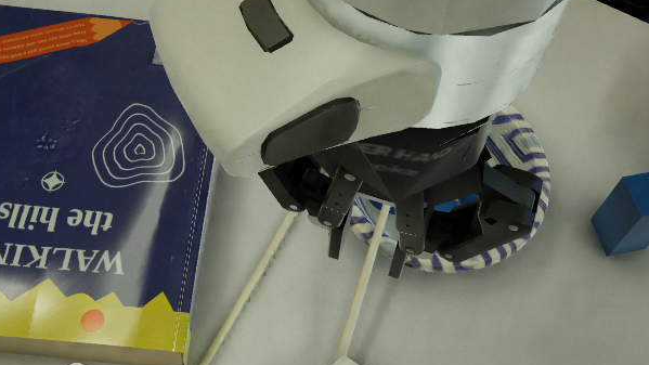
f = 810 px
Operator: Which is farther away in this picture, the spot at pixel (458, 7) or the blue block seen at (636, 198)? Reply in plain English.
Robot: Looks like the blue block seen at (636, 198).
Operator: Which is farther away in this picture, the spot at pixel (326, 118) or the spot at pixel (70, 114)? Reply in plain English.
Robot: Looks like the spot at pixel (70, 114).
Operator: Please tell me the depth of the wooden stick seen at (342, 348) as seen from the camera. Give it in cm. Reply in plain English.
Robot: The wooden stick seen at (342, 348) sits about 48.4 cm away.
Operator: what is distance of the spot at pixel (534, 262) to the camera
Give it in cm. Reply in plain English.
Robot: It's roughly 54.7 cm from the lens.
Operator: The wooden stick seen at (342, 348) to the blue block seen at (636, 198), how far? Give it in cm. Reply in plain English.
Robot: Just about 20.6 cm.
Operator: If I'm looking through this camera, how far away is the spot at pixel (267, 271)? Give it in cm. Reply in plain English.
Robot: 53.3 cm, roughly.
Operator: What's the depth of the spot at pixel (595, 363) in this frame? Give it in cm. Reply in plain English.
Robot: The camera is 51.4 cm from the spot at pixel (595, 363).
